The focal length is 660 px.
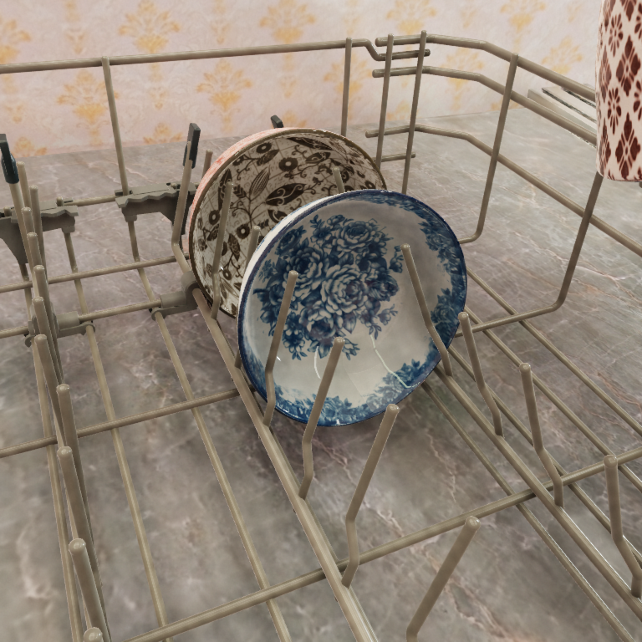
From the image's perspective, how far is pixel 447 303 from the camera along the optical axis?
1.069 ft

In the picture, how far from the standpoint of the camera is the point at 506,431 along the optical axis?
1.197 ft

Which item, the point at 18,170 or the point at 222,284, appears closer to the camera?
the point at 18,170

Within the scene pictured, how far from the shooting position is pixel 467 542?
0.589 ft

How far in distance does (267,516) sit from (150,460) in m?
0.071

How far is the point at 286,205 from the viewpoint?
401 mm

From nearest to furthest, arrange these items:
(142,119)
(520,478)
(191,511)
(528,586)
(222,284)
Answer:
(528,586) < (191,511) < (520,478) < (222,284) < (142,119)

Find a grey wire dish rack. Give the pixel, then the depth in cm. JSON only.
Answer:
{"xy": [34, 218], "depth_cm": 32.3}

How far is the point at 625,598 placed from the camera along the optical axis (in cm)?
24.3

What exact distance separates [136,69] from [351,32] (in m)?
0.235

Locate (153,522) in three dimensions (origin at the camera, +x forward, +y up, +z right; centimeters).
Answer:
(31.2, -9.5, -8.0)

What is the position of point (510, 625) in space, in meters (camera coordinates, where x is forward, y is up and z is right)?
(0.277, -0.129, 0.080)

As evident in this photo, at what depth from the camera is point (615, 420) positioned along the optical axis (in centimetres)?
37.4

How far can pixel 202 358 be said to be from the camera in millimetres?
406

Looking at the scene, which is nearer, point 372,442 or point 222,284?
point 372,442

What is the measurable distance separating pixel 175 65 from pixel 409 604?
0.590 meters

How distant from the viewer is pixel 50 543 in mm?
301

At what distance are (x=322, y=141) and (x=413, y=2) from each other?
1.487ft
